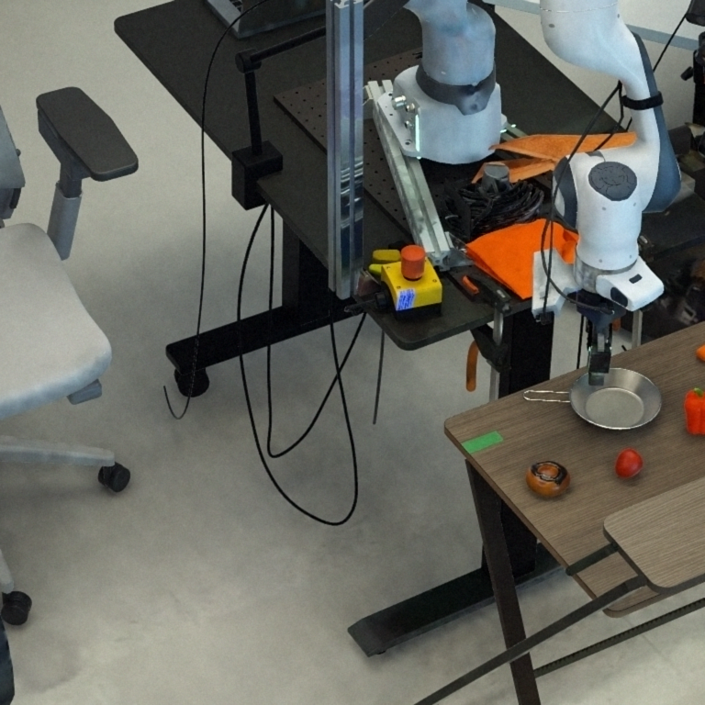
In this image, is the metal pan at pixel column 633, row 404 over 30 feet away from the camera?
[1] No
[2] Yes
1
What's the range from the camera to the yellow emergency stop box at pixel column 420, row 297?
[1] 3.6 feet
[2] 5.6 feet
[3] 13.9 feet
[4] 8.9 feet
3
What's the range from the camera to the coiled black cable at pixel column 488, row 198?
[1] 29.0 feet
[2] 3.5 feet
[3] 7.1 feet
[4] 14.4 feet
4
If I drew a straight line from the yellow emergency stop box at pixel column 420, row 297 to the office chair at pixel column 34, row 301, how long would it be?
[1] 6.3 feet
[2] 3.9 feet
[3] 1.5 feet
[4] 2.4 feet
4
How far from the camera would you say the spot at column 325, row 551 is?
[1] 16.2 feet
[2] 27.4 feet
1
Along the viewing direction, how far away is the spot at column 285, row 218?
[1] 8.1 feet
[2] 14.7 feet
2
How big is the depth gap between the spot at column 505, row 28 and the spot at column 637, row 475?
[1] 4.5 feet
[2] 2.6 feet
2
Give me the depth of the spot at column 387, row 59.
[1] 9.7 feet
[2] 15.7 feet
2
